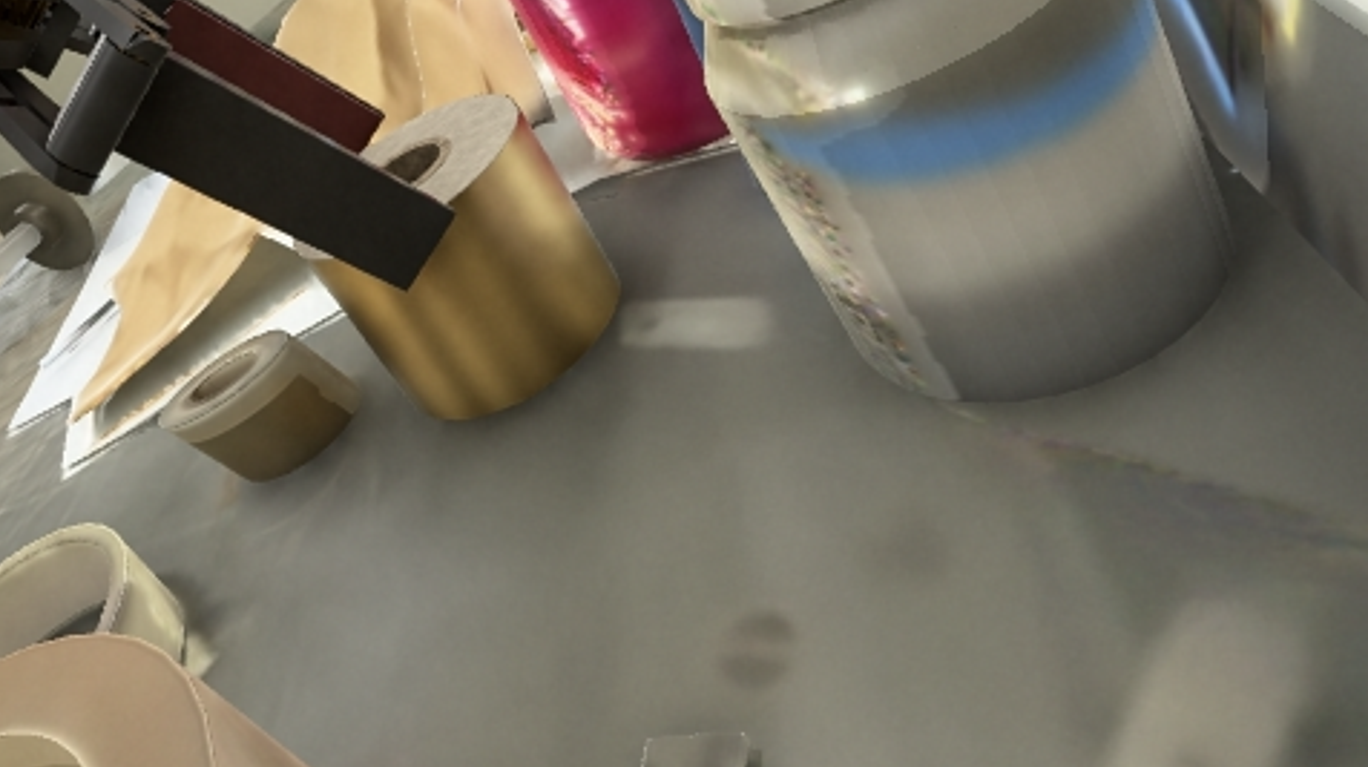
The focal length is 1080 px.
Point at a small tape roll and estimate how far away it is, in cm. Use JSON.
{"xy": [268, 397], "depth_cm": 32.0}
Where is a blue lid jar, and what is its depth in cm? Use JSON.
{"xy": [981, 234], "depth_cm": 19.2}
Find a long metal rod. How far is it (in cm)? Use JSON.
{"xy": [53, 231], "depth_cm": 61.3}
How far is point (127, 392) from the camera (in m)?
0.443
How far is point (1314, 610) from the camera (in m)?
0.158
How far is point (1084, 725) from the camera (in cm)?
16.2
